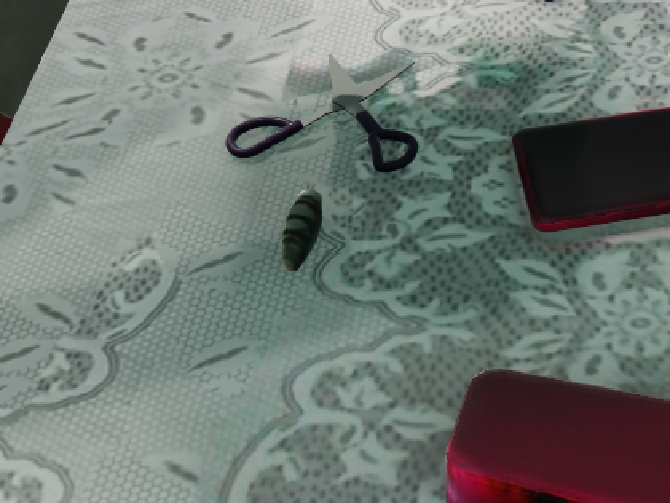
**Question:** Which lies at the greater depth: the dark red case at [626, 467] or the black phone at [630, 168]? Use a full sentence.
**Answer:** Of the dark red case at [626, 467] and the black phone at [630, 168], the camera is farther from the black phone.

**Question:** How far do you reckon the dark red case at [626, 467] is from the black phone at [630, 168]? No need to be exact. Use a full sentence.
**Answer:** The dark red case at [626, 467] and the black phone at [630, 168] are 0.23m apart.

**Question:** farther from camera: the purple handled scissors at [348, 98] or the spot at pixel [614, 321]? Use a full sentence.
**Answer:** In terms of distance to the camera, between the purple handled scissors at [348, 98] and the spot at pixel [614, 321] the larger belongs to the purple handled scissors at [348, 98].

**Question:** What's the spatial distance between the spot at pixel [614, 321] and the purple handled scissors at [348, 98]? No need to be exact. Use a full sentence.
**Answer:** The distance from the spot at pixel [614, 321] to the purple handled scissors at [348, 98] is 0.23m.

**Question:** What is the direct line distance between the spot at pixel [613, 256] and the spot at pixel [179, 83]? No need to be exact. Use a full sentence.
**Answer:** distance from the spot at pixel [613, 256] to the spot at pixel [179, 83] is roughly 0.30m

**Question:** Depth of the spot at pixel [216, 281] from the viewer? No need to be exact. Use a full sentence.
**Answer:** From the lens, the spot at pixel [216, 281] is about 0.94m away.

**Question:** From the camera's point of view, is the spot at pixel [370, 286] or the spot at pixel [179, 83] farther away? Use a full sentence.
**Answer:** Of the spot at pixel [179, 83] and the spot at pixel [370, 286], the more distant from the viewpoint is the spot at pixel [179, 83].

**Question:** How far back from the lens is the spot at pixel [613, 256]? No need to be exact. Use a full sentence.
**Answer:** The spot at pixel [613, 256] appears at a camera distance of 0.91m.

